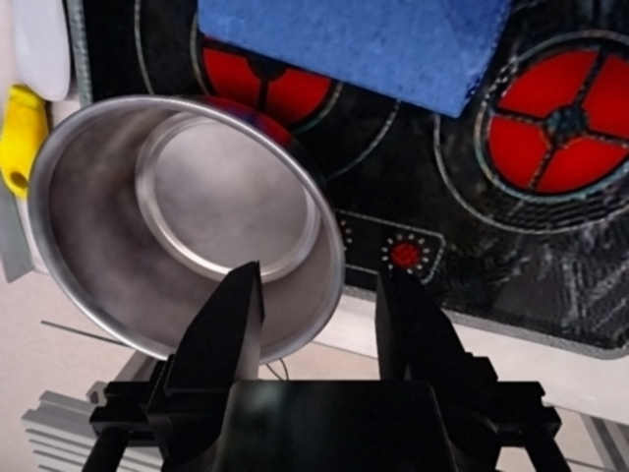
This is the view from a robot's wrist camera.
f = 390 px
TCP vertical move in camera frame for point (618, 308) ... down
point (593, 297) left or right of hand ... right
point (593, 297) up/down offset (gripper frame) ... 36 mm down
TCP correction for point (338, 230) ... 5 mm right; 17 mm up
point (593, 297) ahead of fingertips along the approach axis ... 38 mm
